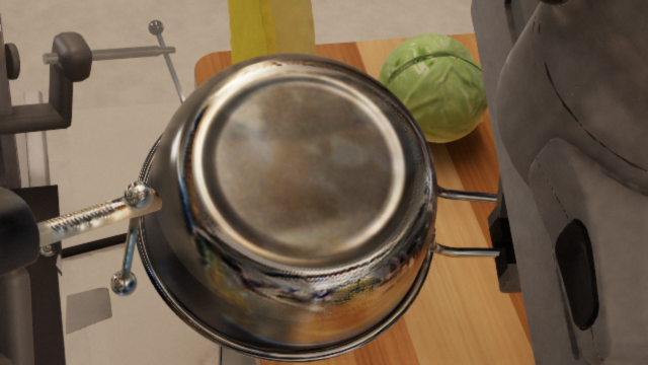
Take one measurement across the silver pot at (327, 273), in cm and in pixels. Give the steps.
Real size ≈ 12.2 cm
Edges: (193, 330), (407, 109)
Apparent size = √((407 − 193)² + (330 − 109)²) = 308 px
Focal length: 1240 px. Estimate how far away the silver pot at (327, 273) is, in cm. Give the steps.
Depth = focal length × real size ÷ apparent size = 1240 × 12.2 ÷ 308 = 49.1 cm
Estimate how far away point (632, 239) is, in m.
0.36
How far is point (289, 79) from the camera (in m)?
0.49
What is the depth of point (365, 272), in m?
0.46
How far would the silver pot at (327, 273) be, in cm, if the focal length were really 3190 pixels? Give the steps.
Depth = focal length × real size ÷ apparent size = 3190 × 12.2 ÷ 308 = 126.4 cm
